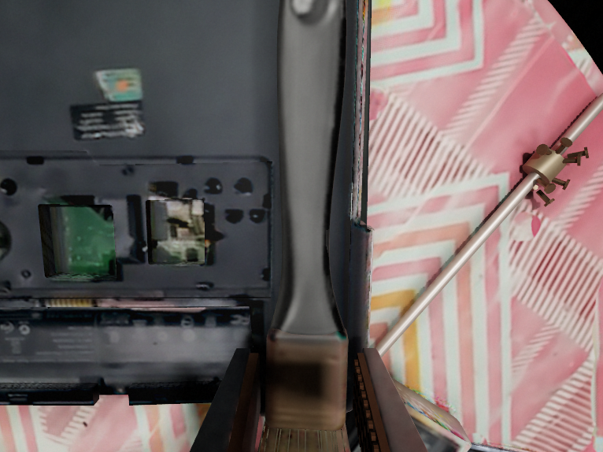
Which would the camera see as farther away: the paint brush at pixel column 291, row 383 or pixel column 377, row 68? Farther: pixel column 377, row 68
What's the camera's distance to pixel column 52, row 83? Close to 0.144 meters.
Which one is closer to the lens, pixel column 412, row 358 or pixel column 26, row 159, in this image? Going with pixel column 26, row 159.
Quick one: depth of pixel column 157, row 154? Looks like 0.148 meters.
